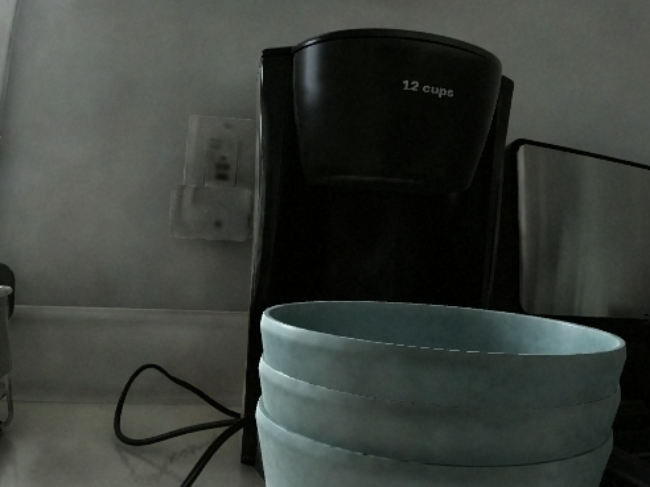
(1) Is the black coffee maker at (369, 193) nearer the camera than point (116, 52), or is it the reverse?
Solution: The black coffee maker at (369, 193).
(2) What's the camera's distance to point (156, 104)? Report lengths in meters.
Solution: Point (156, 104) sits about 0.629 m away.
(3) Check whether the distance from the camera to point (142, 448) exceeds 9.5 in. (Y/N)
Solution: Y
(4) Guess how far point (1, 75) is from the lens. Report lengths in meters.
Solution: Maybe 0.577 m.
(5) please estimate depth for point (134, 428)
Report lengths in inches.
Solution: I'd estimate 20.5 in.
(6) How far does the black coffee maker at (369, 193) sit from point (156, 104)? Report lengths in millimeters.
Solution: Looks like 251 mm.
